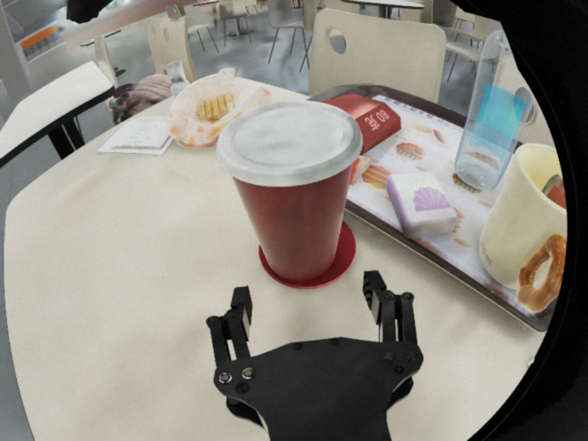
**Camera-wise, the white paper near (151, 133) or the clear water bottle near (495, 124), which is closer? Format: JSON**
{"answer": "clear water bottle"}

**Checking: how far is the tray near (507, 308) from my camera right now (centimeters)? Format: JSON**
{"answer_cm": 18}

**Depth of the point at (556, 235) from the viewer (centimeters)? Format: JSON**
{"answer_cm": 14}

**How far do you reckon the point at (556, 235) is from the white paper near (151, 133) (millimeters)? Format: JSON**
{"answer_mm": 556}

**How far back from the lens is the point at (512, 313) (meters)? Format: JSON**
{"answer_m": 0.18}

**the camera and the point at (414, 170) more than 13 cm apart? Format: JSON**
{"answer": true}

